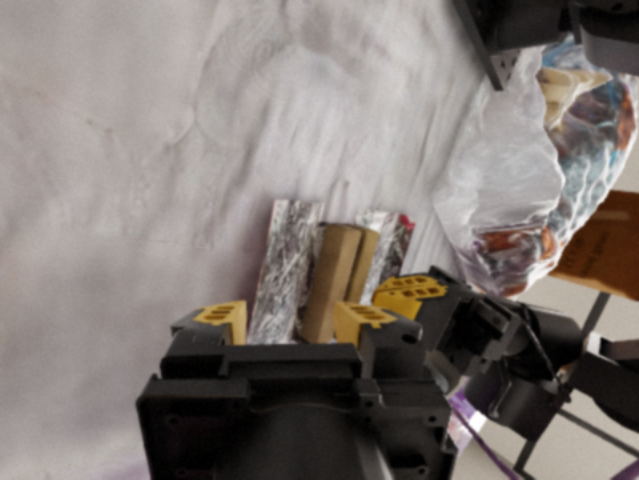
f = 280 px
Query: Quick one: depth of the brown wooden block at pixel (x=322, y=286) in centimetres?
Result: Roughly 26.6 cm
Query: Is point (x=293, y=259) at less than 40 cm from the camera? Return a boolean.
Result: True
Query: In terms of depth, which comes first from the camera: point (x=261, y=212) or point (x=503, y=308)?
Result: Point (x=261, y=212)
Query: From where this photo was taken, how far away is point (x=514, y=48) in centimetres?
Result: Roughly 34.3 cm
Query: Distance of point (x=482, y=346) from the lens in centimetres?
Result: Roughly 26.1 cm
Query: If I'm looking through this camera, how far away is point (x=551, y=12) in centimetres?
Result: Roughly 30.0 cm
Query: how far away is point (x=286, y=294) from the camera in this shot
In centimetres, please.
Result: Roughly 24.2 cm
